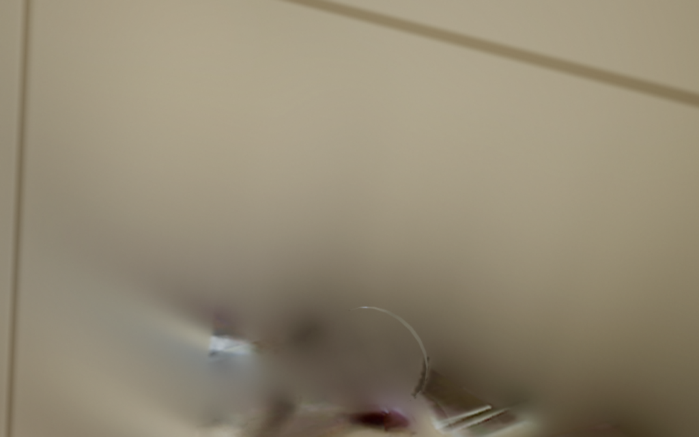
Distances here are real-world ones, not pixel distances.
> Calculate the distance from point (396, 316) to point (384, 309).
About 0.7 cm
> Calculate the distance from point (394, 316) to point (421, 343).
About 1.8 cm
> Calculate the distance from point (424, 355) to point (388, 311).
About 2.7 cm
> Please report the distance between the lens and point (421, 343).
About 34.1 cm
